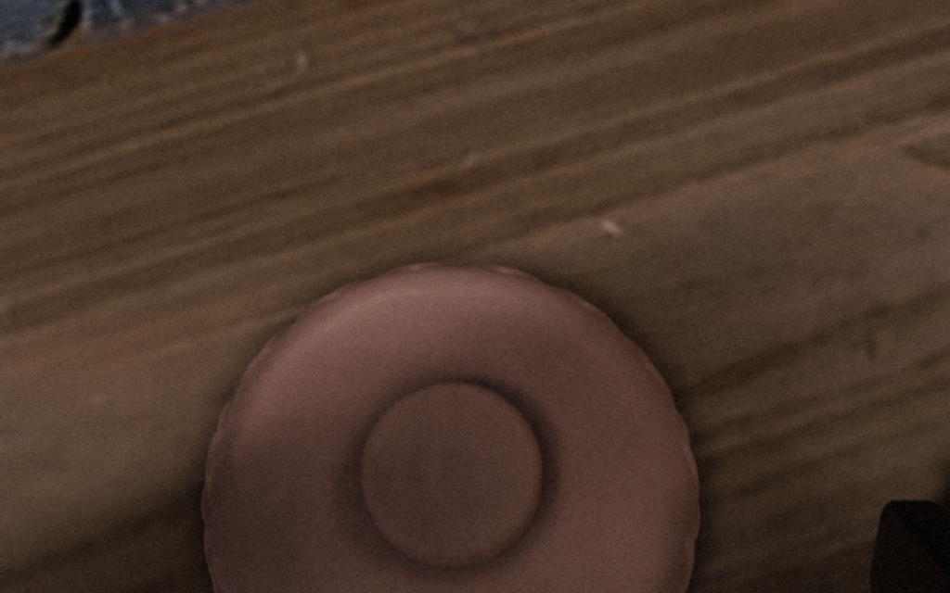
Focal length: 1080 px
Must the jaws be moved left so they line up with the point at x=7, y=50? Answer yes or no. yes
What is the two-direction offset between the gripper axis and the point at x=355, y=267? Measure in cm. The sideways and vertical offset from the gripper's axis to the point at x=355, y=267 is 1.5 cm left and 1.3 cm down.
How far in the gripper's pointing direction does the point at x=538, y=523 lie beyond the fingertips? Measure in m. 0.047 m in the pointing direction.
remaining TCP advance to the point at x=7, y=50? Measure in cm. About 12.7 cm along the axis.
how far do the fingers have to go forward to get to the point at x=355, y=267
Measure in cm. The point at x=355, y=267: 9.4 cm.
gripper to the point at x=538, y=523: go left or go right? The point at x=538, y=523? right.
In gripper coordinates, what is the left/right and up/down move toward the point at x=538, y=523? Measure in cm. It's 1.5 cm right and 3.3 cm down in the gripper's frame.
